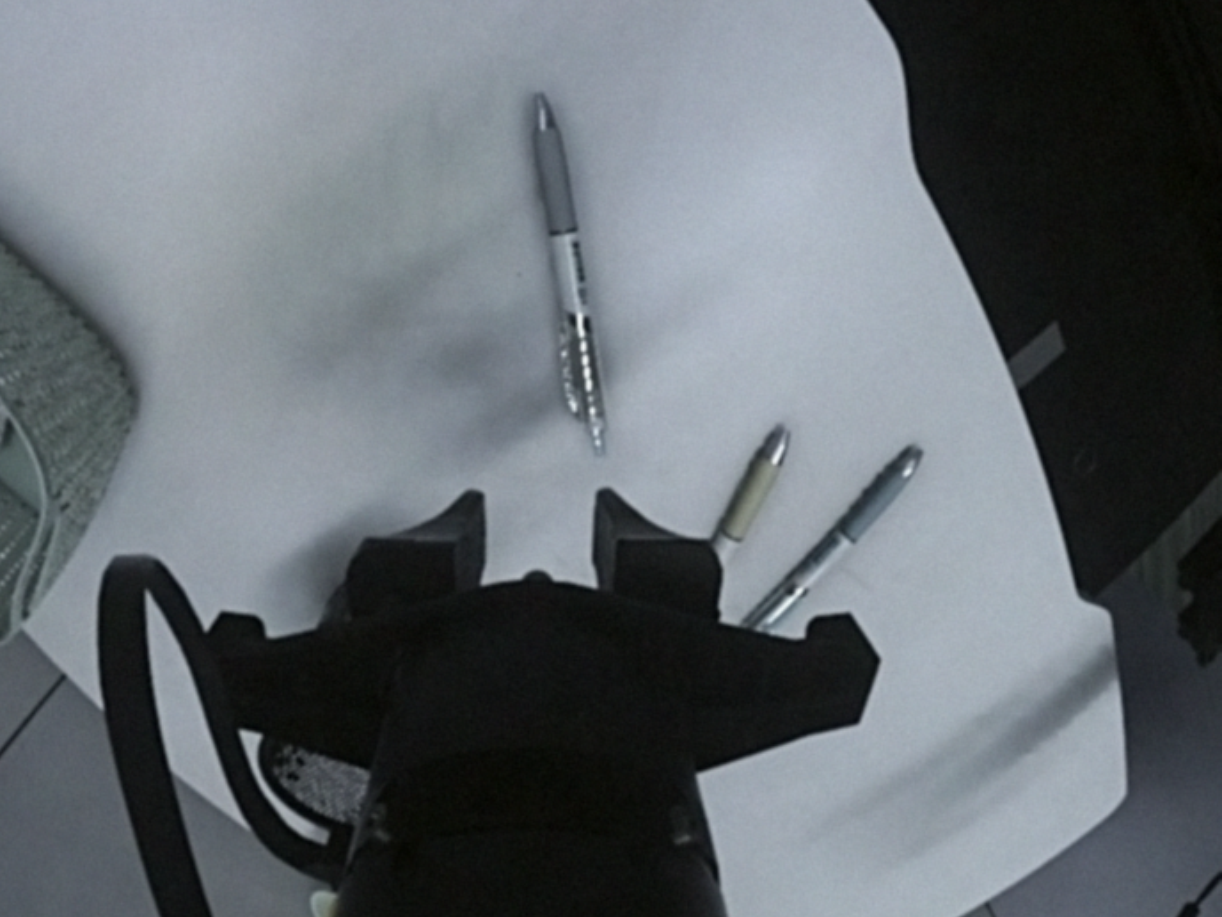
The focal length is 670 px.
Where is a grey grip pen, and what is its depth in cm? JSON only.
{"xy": [574, 267], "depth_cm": 25.4}
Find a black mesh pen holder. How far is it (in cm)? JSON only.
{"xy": [265, 761], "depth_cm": 21.4}
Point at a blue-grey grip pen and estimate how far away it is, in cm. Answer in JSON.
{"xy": [892, 480], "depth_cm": 28.2}
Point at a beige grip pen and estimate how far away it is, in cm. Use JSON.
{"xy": [737, 521], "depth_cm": 28.6}
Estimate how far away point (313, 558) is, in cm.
30.4
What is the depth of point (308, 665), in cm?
11.8
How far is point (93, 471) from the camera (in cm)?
23.7
